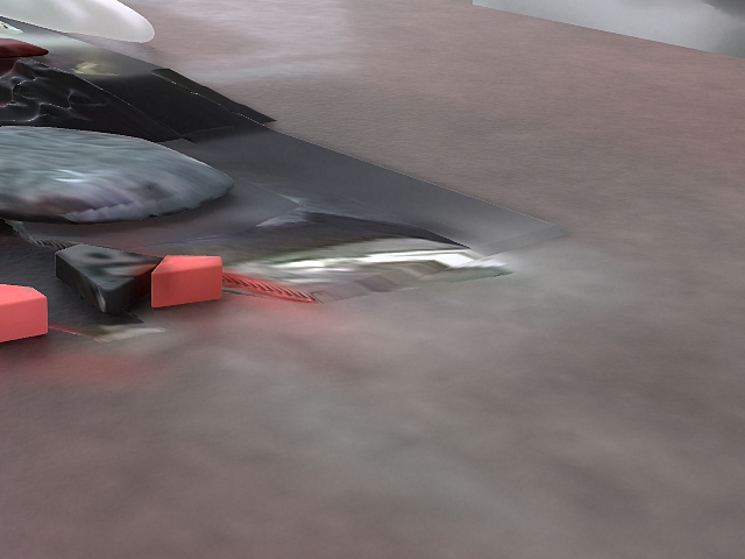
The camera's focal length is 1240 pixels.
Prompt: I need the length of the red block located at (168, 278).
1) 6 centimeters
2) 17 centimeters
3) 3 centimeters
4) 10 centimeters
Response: 3

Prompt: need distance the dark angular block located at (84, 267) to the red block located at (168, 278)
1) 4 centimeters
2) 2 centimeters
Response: 1

